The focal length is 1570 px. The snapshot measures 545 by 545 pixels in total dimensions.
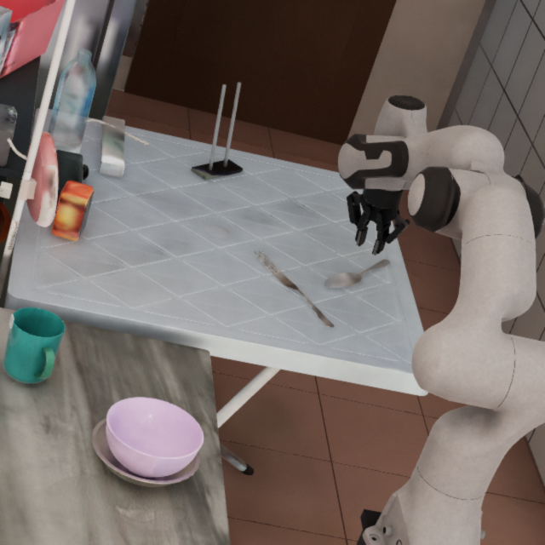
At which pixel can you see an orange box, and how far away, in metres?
(68,203), 2.898 metres

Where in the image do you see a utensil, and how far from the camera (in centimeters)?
(352, 277), 310.9 centimeters

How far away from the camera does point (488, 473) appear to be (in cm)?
228.7

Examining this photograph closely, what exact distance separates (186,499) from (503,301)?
558 millimetres

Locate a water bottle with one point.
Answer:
(70, 122)

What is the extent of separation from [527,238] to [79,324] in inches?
31.86

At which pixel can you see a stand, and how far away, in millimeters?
(217, 169), 3360 millimeters

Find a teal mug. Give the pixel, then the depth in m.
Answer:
[35,361], 2.450 m

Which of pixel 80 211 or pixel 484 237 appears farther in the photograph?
pixel 80 211

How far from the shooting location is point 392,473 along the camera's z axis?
13.005ft

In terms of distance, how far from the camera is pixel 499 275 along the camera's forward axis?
7.431 feet

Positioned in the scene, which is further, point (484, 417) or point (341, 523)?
point (341, 523)

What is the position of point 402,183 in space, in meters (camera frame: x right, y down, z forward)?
(0.233, -0.160, 2.814)

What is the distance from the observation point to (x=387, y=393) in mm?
4291

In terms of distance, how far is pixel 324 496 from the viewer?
12.436 feet

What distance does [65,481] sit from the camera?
90.59 inches

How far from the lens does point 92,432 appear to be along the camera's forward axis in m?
2.426

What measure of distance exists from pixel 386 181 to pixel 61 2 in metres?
0.951

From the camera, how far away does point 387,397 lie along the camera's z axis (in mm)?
4274

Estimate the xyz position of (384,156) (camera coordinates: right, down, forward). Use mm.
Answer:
(191, -198, 2673)

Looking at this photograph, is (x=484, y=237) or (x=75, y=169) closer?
(x=484, y=237)

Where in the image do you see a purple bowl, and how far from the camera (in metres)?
[136,431], 2.422 metres

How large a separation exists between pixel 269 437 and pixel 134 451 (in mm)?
1659
